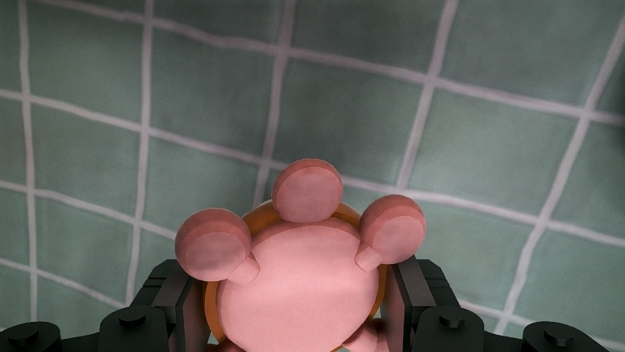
(1) i need the depth for the turtle toy at pixel (x=316, y=296)
Report lengths in cm.
Solution: 12.9 centimetres
(2) Let me know the depth of the spot at (x=373, y=43). Report lengths in cm.
Solution: 17.2 centimetres
(3) Tell me whether the spot at (x=159, y=191) is closer to the camera than the spot at (x=213, y=223). Answer yes or no.
Solution: No
(4) Give the depth of the spot at (x=445, y=130) relative to the camera. Report lengths in cm.
Solution: 17.7 centimetres
(5) Tell me the distance between the turtle toy at pixel (x=316, y=296) and the spot at (x=445, y=130). Report lengths in cm.
Solution: 7.6 centimetres
